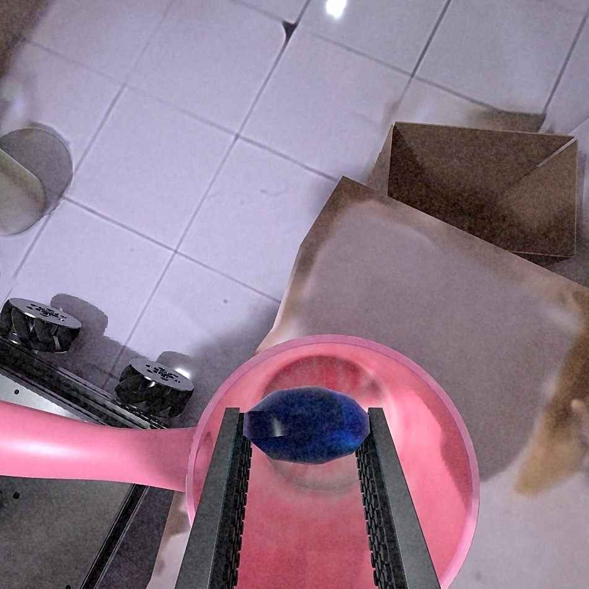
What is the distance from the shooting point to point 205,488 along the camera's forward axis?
0.303 feet

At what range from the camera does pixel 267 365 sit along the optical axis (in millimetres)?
217

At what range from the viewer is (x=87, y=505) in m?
0.684

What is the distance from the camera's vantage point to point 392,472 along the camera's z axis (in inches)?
3.76

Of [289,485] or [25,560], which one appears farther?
[25,560]

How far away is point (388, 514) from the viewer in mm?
87

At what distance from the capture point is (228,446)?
0.103 m

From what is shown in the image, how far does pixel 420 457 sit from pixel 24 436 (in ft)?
0.748

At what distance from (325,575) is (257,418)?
0.178 metres

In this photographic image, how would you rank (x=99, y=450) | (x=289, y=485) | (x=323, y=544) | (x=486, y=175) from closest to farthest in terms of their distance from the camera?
(x=99, y=450) → (x=323, y=544) → (x=289, y=485) → (x=486, y=175)

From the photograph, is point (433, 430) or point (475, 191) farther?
point (475, 191)

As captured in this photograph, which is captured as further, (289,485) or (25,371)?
(25,371)

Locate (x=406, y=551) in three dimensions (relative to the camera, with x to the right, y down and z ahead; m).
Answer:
(0.025, 0.058, 0.080)

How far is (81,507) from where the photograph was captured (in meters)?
0.684

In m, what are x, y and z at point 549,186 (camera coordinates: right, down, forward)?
(0.503, -0.212, 0.706)

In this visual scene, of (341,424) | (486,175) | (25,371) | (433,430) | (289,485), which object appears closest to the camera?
(341,424)

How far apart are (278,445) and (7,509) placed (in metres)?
0.897

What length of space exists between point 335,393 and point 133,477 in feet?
0.459

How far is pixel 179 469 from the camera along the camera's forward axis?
0.590ft

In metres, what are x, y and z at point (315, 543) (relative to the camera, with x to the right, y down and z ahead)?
(0.014, 0.163, 0.232)

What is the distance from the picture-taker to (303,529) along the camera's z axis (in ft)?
0.804

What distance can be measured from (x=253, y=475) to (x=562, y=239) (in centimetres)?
68.8

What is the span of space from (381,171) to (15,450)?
0.708m
